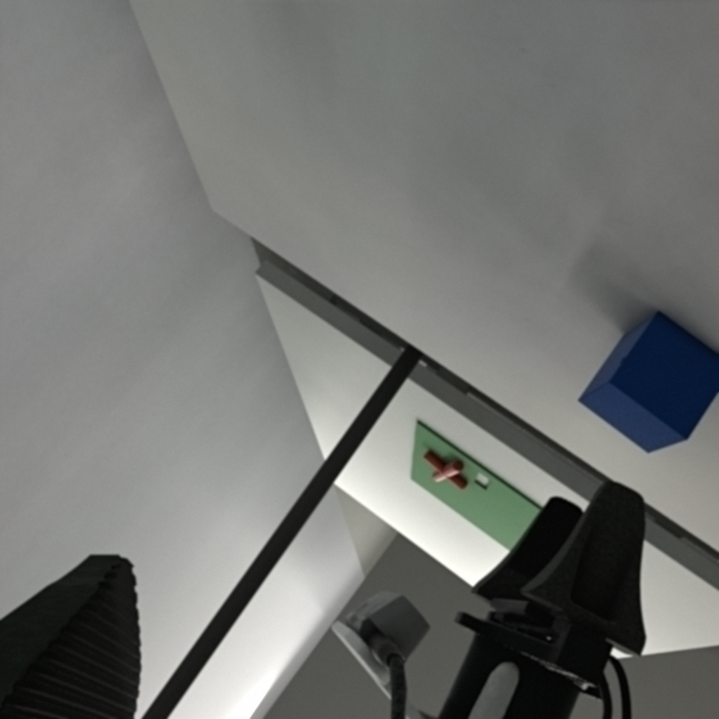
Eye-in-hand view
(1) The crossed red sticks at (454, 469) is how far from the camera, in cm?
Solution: around 95.6 centimeters
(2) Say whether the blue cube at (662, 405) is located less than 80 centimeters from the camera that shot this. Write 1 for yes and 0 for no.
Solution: 1
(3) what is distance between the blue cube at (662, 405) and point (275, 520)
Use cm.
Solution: around 145.4 centimeters
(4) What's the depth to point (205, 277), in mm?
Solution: around 891 millimeters
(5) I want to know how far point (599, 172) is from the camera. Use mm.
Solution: around 392 millimeters
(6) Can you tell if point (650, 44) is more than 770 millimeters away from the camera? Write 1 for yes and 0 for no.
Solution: 0
